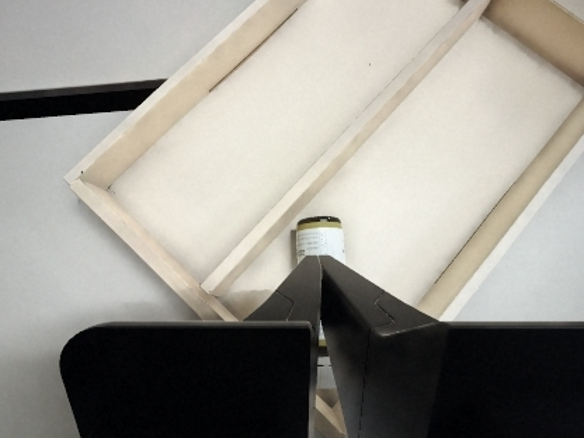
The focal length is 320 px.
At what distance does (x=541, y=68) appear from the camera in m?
0.205

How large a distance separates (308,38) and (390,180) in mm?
105

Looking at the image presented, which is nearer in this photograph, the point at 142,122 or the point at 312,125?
the point at 142,122

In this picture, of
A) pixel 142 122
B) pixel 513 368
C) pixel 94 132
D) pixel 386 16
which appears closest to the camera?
pixel 513 368

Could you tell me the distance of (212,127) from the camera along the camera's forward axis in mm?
187

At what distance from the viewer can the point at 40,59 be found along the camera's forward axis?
0.194m

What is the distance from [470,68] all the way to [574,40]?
54 millimetres

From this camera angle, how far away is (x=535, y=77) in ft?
0.666

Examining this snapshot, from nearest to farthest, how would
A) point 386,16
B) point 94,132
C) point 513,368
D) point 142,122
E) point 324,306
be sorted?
1. point 513,368
2. point 324,306
3. point 142,122
4. point 94,132
5. point 386,16

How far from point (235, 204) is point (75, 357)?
0.145 m

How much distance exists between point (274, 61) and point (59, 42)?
0.136 meters

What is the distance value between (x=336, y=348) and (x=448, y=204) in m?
0.135

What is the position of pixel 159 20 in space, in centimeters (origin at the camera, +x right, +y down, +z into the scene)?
(-8.6, -12.8, 20.3)

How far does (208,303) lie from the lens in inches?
5.62

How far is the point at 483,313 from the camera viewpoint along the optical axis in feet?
0.570

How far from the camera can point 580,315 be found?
176 mm

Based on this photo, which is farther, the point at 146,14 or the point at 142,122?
the point at 146,14

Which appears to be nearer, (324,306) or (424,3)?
(324,306)

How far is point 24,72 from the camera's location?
0.192 metres

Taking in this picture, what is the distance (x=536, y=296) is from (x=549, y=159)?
75 millimetres

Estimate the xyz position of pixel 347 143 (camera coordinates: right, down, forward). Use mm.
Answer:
(28, -38, 161)

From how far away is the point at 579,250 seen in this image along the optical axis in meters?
0.183

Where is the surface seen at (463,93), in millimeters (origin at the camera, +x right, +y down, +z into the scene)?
(105, -77, 199)
